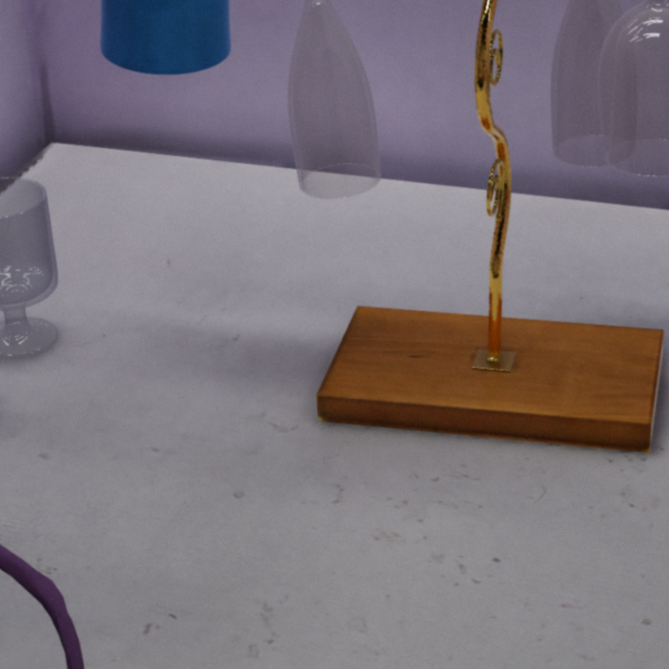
lens-to-wine glass rack at pixel x=575, y=396 distance:
41.3 in
point x=280, y=485 camera range:
39.9 in
camera-to-clear wine glass at pixel x=663, y=38 distance:
36.9 in
